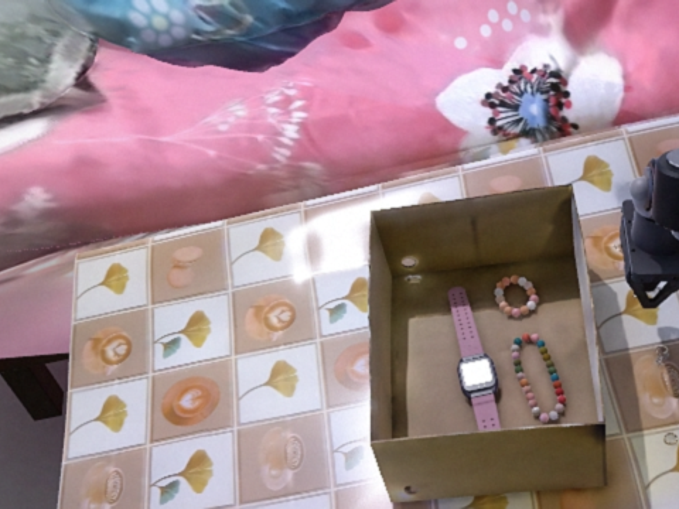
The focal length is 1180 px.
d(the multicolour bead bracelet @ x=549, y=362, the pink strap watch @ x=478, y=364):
8 centimeters
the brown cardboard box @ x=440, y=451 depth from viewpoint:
115 centimeters
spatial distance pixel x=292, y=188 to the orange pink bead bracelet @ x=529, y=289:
36 centimeters
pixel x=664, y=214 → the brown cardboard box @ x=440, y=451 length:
31 centimeters
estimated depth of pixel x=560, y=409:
124 centimeters
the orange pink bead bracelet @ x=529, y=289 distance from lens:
135 centimeters
